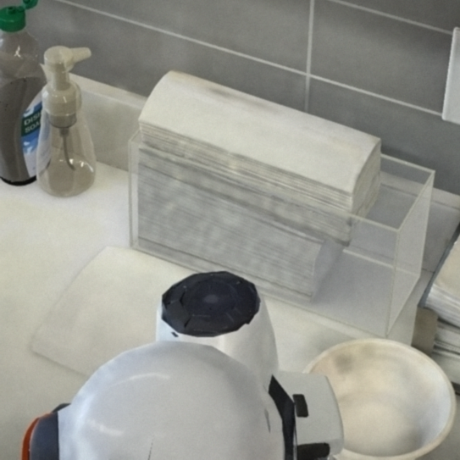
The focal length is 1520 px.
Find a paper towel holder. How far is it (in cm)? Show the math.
Pixel: (285, 253)
Edge pixels: (128, 164), (422, 258)
Apparent span = √((422 - 128)² + (258 - 164)²) = 309 px
Real span ≈ 32.6 cm
Distance from the camera = focal length × real span / apparent span = 1520 × 32.6 / 309 = 160.4 cm
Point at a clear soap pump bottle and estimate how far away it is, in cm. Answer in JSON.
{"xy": [73, 163], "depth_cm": 170.8}
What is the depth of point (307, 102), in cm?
163.3
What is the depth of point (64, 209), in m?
1.724
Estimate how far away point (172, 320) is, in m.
1.030
